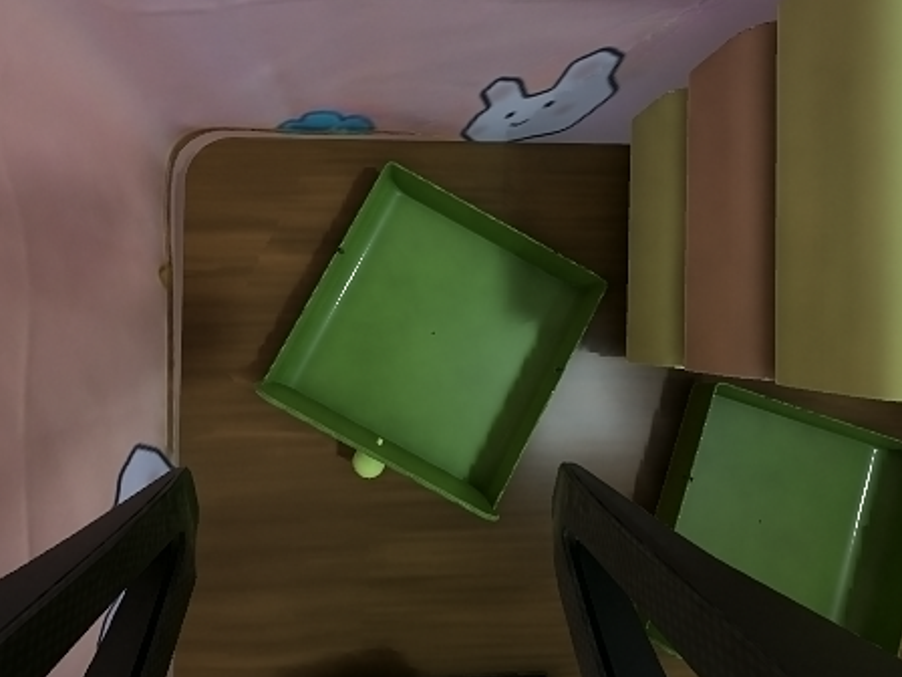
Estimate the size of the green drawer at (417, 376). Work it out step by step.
Actual size ~ 22.3 cm
Endpoints: (362, 477), (503, 222)
Size in the image = sqrt((503 - 362)**2 + (477 - 222)**2) = 291 px
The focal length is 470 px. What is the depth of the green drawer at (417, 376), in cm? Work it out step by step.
Distance = focal length * actual size / size in the image = 470 * 22.3 / 291 = 36.0 cm
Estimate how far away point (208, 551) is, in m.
0.377
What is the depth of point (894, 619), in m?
0.366
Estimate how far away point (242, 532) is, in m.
0.379
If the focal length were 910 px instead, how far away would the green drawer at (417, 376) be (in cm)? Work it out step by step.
Distance = focal length * actual size / size in the image = 910 * 22.3 / 291 = 69.7 cm
